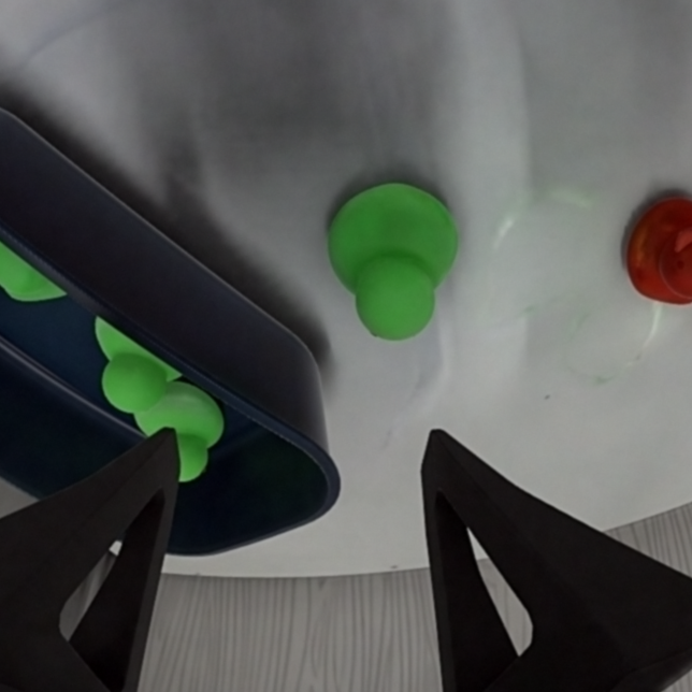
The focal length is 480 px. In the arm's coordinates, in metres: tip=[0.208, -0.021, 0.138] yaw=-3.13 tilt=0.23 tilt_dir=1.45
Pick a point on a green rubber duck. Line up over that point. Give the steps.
Green rubber duck: at (387, 256)
Where the gripper would land: (318, 236)
Error right in the picture ≈ 0.025 m
Error up in the picture ≈ 0.008 m (measured in the arm's xy plane; from this camera angle, the point appears below the landing spot)
Picture right, in the arm's axes = (cos(yaw), sin(yaw)) = (cos(-3.13), sin(-3.13)) = (-1.000, -0.012)
Picture up, in the arm's axes = (-sin(yaw), cos(yaw)) = (0.012, -1.000)
Move = error right * picture right + error up * picture up = 0.025 * (-1.000, -0.012) + 0.008 * (0.012, -1.000) = (-0.025, -0.008) m
Target = tip + move = (0.208, -0.021) + (-0.025, -0.008) = (0.183, -0.029) m
Length of the move = sqrt((-0.025)^2 + (-0.008)^2) = 0.026 m
Lined up before moving (within 0.02 m)? 0.026 >= 0.02, so no
